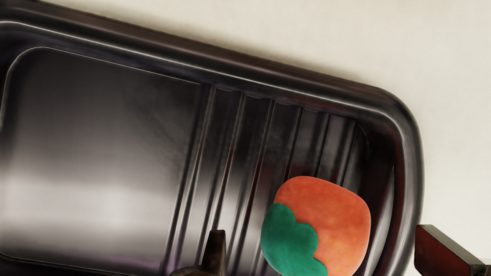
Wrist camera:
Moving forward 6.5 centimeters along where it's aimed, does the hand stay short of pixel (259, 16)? no
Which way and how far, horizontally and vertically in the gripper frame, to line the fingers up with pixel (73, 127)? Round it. 13 centimeters left and 5 centimeters up
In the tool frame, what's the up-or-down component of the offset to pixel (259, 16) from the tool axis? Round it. 11 centimeters up
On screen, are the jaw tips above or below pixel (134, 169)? below
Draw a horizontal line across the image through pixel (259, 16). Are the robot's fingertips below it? yes
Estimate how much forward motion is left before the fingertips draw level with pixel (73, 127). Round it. 2 centimeters
